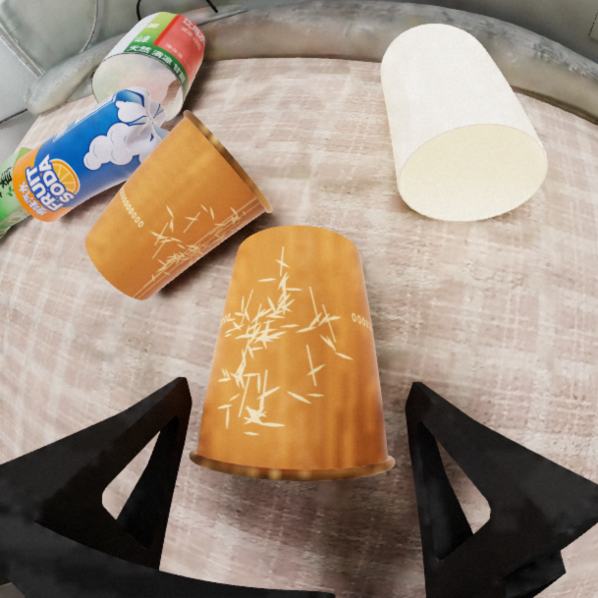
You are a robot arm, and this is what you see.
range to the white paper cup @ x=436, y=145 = 17.6 centimetres
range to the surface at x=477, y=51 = 11.0 centimetres
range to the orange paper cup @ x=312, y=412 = 8.5 centimetres
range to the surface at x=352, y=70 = 21.1 centimetres
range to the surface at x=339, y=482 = 13.3 centimetres
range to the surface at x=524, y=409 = 12.5 centimetres
